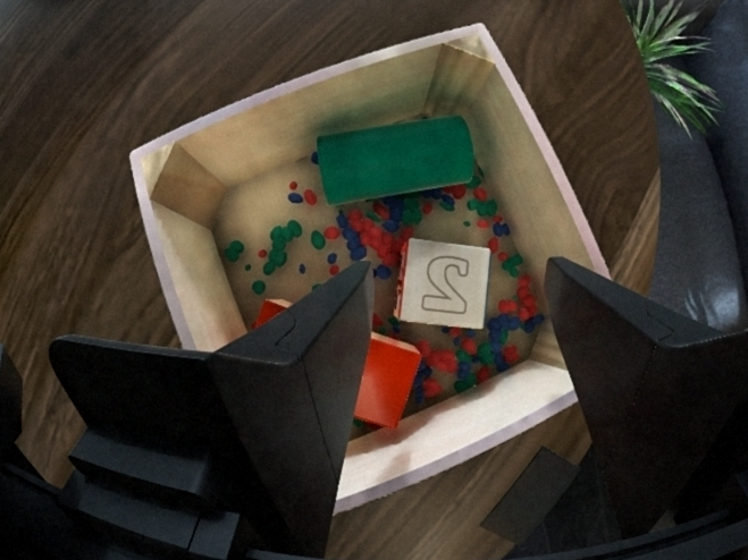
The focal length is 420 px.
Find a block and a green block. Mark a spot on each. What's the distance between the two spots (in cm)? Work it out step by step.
Block: at (446, 279), depth ~ 14.7 cm
Green block: at (403, 164), depth ~ 15.4 cm
Difference in the image plane ~ 4.5 cm
Depth difference = 15.4 - 14.7 = 0.7 cm
Total distance = sqrt(difference in the image plane**2 + depth difference**2) = sqrt(4.5**2 + 0.7**2) = 4.6 cm
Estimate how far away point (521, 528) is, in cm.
16.6
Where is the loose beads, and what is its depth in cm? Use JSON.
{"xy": [496, 358], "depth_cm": 17.1}
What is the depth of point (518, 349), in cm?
17.6
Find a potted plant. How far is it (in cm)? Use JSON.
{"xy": [663, 69], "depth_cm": 80.0}
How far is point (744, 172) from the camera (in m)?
0.901
